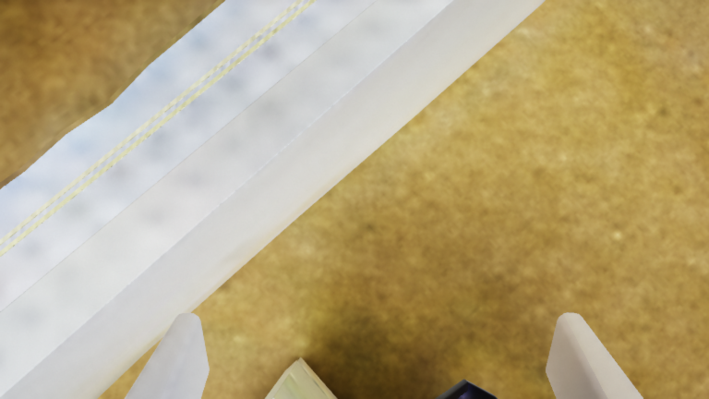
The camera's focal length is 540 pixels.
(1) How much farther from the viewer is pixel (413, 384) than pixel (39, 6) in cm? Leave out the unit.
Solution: 22
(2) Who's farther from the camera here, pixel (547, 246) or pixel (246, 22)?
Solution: pixel (547, 246)
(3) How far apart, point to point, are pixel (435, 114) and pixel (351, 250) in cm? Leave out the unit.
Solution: 13
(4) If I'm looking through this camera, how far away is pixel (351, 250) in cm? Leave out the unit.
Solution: 43
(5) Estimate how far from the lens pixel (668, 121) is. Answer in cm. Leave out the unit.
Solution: 46
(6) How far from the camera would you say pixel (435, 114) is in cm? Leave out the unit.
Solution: 45
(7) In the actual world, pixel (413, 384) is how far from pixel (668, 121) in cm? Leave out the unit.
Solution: 31
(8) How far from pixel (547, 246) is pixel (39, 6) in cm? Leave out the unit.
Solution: 38
